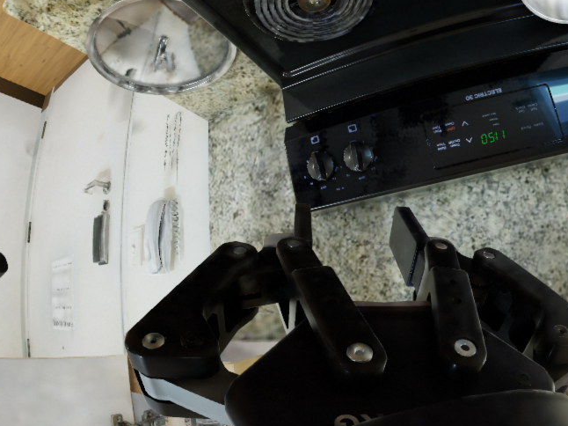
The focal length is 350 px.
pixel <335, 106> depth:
656 mm.
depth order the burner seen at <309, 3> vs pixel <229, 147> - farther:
Pixel <229, 147>.
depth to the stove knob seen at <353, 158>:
568 mm.
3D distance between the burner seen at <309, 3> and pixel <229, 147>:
456 mm.
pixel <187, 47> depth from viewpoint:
630 mm.
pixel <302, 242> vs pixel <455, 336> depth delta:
50 mm.
